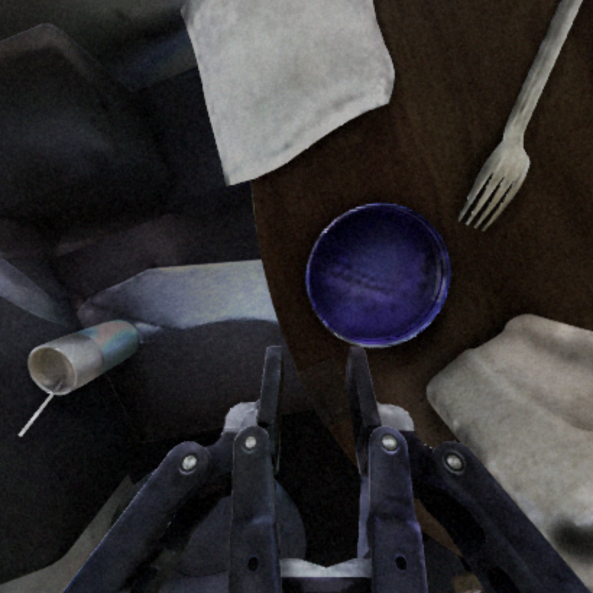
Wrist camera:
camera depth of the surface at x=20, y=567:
64.0 centimetres.
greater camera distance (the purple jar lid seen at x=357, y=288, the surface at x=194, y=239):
The surface at x=194, y=239.
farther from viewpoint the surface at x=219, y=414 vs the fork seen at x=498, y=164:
The surface at x=219, y=414.
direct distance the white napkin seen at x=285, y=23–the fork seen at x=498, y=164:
14.8 centimetres.
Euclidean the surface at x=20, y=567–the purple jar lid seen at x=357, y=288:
100.5 centimetres.
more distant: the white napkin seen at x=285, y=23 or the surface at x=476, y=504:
The white napkin seen at x=285, y=23.
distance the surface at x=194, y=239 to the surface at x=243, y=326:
31.1 centimetres.
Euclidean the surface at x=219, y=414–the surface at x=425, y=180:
103.6 centimetres.
